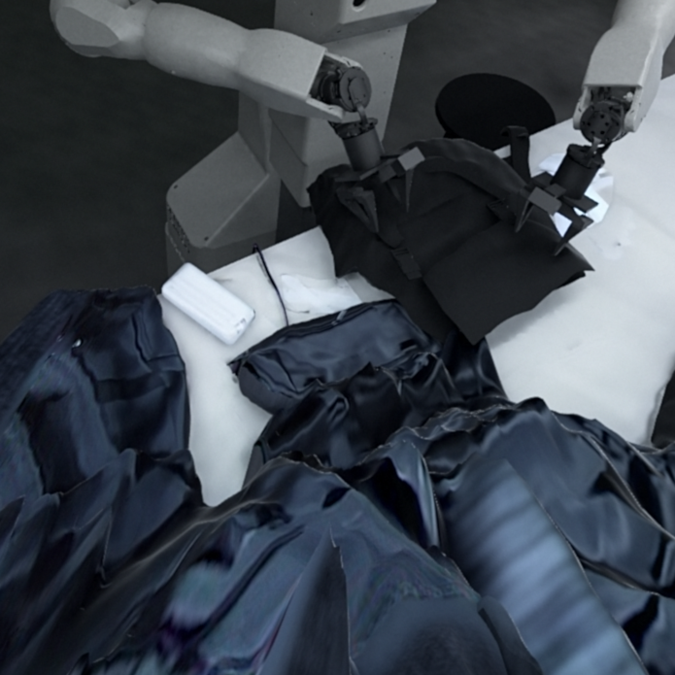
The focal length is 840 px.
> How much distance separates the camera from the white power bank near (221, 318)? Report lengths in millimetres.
1319
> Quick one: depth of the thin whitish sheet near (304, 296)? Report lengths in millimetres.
1394
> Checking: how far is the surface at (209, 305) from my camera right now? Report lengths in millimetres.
1330
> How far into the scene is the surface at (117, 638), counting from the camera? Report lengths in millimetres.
881
